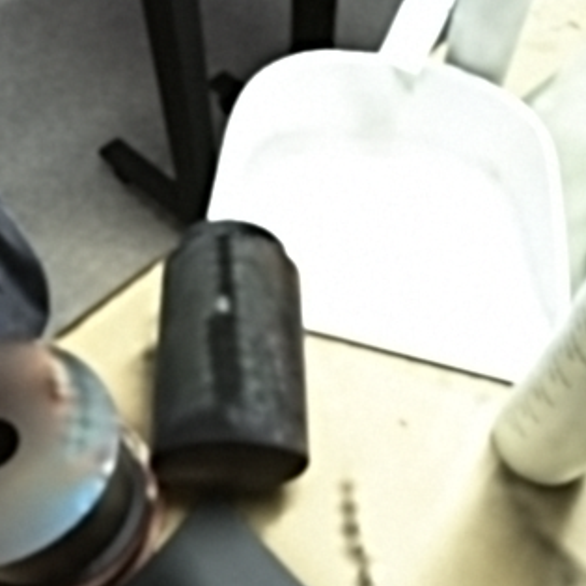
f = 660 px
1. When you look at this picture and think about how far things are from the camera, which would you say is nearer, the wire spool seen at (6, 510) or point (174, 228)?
The wire spool seen at (6, 510) is nearer.
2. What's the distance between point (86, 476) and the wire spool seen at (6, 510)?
About 32mm.
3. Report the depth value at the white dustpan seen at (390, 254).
It's about 486mm away.
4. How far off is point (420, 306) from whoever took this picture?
Approximately 461mm.
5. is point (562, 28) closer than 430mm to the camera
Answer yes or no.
No
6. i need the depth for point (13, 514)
It's roughly 268mm from the lens.
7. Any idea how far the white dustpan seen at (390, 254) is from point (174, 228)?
approx 1270mm
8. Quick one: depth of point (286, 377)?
It's roughly 348mm from the lens.
